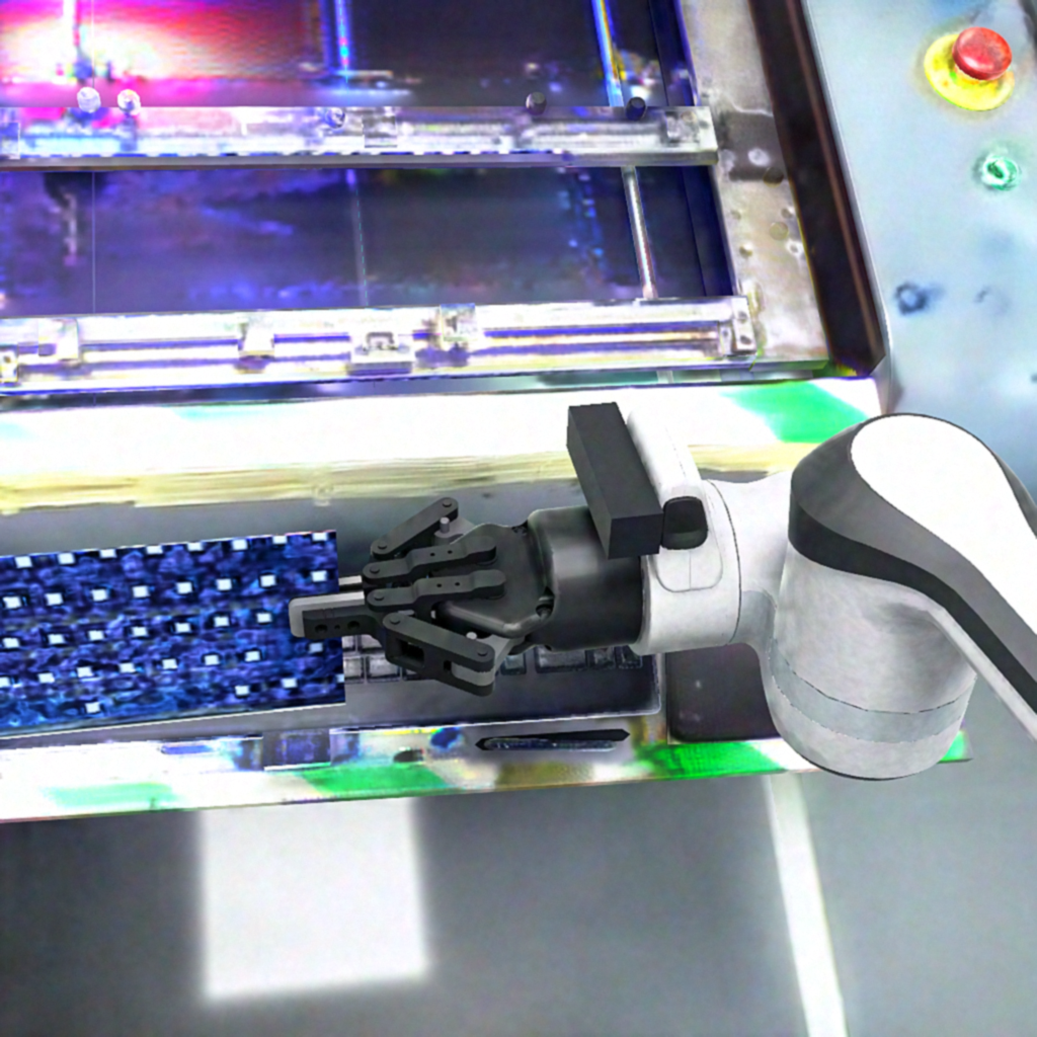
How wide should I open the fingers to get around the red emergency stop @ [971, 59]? 38 millimetres
